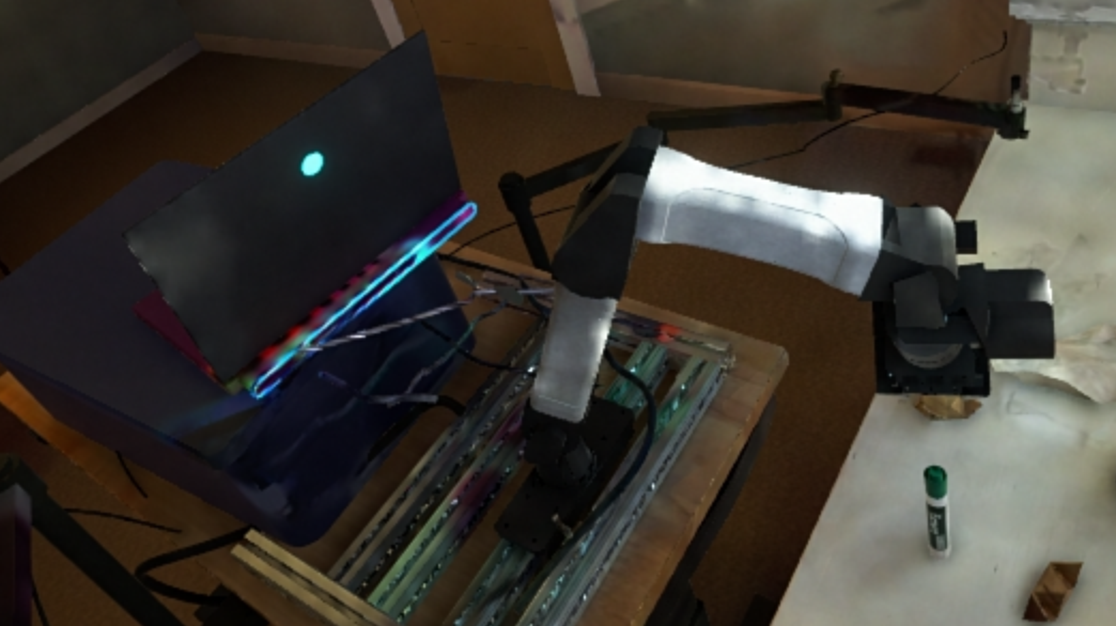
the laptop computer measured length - 426 millimetres
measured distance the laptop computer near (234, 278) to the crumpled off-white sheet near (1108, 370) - 873 millimetres
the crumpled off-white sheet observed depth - 851 millimetres
